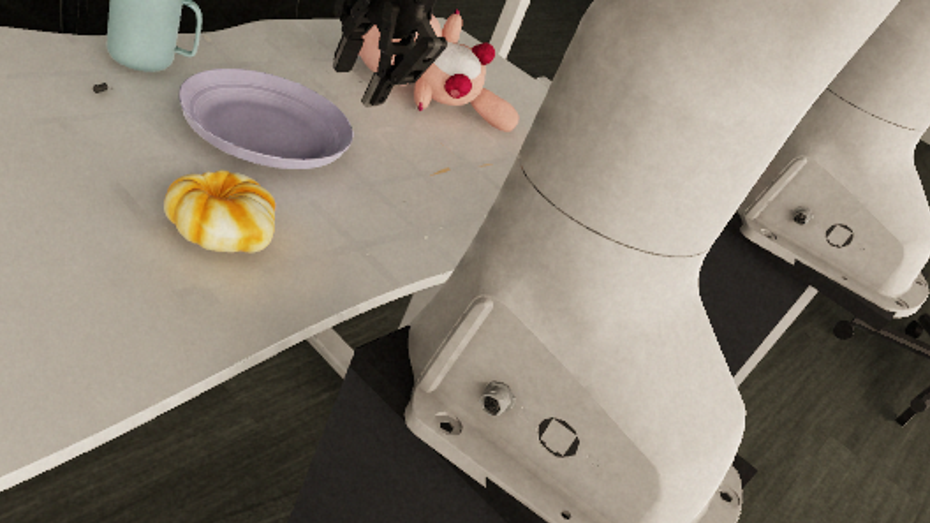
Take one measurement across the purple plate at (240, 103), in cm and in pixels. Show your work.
Actual size: about 19.2 cm
Edge pixels: (179, 90), (348, 146)
Size in the image = sqrt((348 - 179)^2 + (146 - 90)^2) = 178 px
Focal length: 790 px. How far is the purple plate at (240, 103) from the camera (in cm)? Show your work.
Distance from the camera = focal length * actual size / size in the image = 790 * 19.2 / 178 = 85.2 cm
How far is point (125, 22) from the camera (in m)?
0.866
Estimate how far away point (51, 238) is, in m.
0.650
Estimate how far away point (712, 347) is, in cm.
42.0
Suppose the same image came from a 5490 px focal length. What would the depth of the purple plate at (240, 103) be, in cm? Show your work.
Distance from the camera = focal length * actual size / size in the image = 5490 * 19.2 / 178 = 592.2 cm
